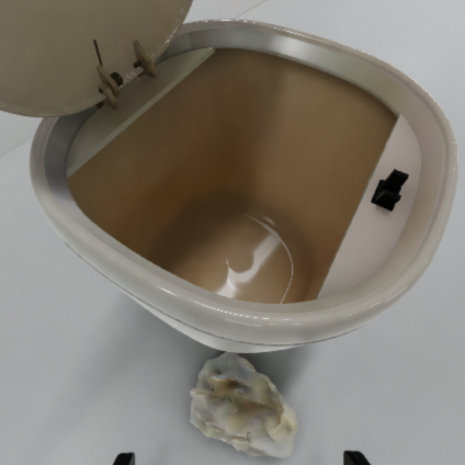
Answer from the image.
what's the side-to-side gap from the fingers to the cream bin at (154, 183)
5.2 cm left
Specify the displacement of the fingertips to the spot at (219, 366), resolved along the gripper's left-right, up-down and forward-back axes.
0.7 cm left / 2.0 cm up / 3.7 cm forward
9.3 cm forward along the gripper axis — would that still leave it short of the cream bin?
no
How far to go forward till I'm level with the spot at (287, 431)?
1.9 cm
